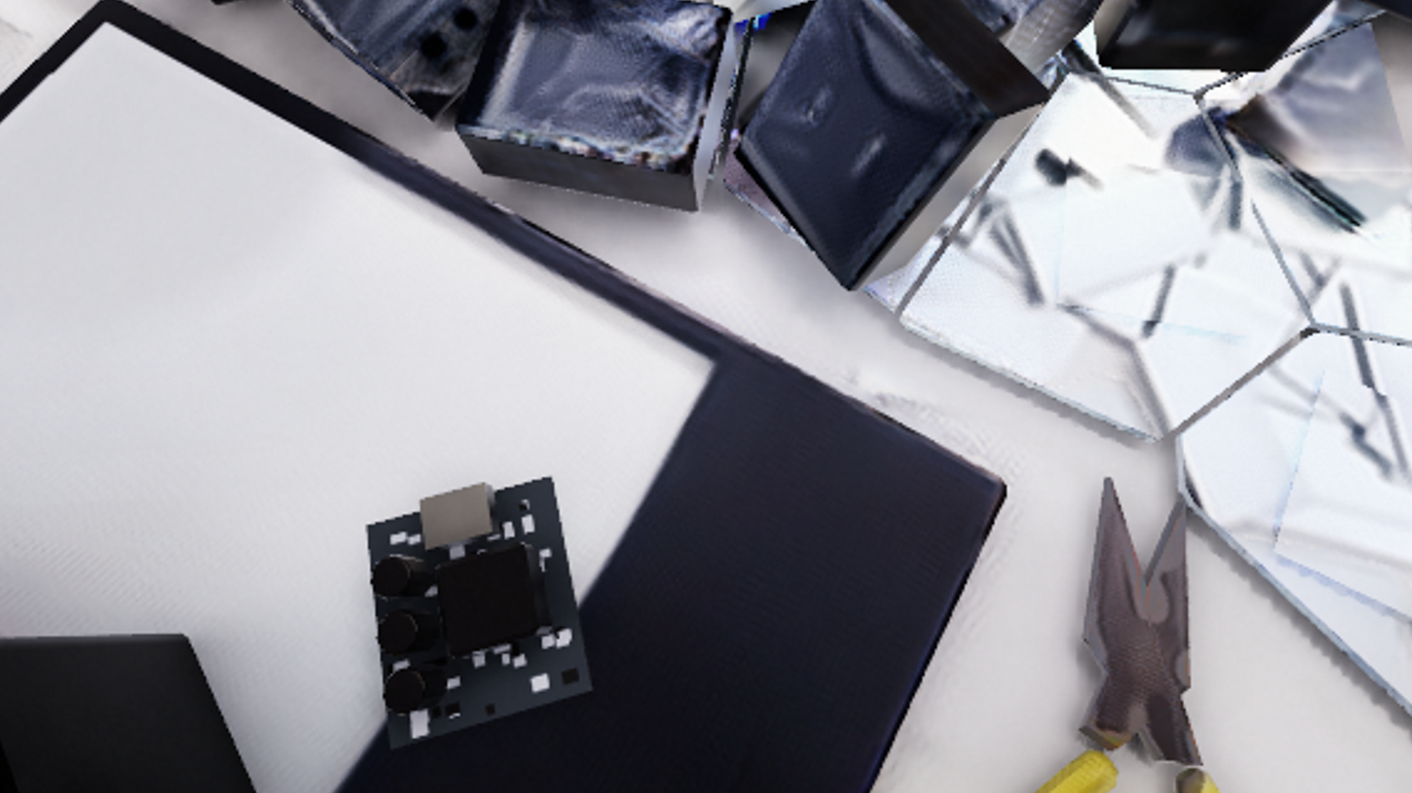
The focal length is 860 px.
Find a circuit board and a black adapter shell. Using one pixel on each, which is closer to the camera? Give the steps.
Circuit board: at (505, 610), depth ≈ 15.7 cm
Black adapter shell: at (115, 754), depth ≈ 13.2 cm
Depths: 13.2 < 15.7
Closer: black adapter shell
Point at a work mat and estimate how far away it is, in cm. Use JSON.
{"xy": [73, 299], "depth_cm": 19.2}
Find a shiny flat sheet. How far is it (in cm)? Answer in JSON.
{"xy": [1375, 490], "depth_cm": 17.5}
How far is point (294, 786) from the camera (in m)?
0.159
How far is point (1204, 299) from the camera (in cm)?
18.9
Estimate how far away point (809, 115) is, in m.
0.172
